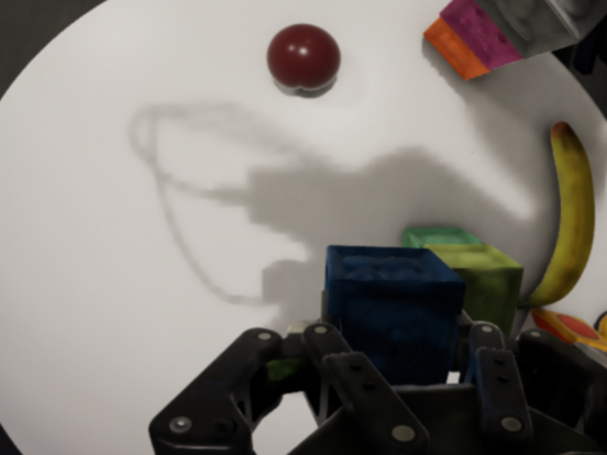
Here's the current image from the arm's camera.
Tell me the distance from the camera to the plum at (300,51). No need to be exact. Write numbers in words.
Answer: Nine inches
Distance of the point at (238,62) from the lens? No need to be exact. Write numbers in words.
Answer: Eleven inches
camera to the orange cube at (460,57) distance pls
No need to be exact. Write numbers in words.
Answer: Ten inches
